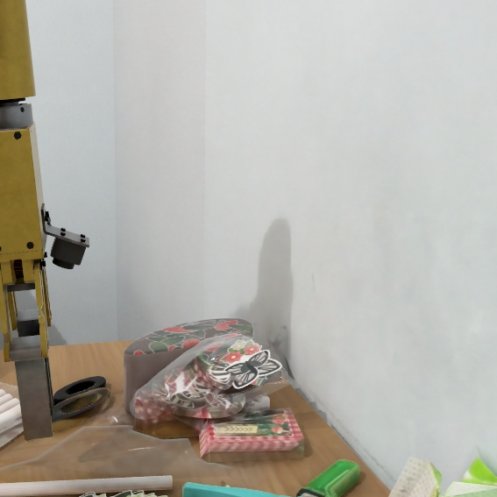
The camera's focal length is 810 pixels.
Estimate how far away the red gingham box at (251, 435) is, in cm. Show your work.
Physical size ≈ 9.4 cm
Opposite edges: (199, 439), (301, 432)
Size in the image = √((301 − 199)² + (439 − 432)²) = 102 px
Depth = focal length × physical size ÷ size in the image = 810 × 9.4 ÷ 102 = 74.6 cm
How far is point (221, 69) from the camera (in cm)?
112.2
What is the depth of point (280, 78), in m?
0.899
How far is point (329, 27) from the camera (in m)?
0.765
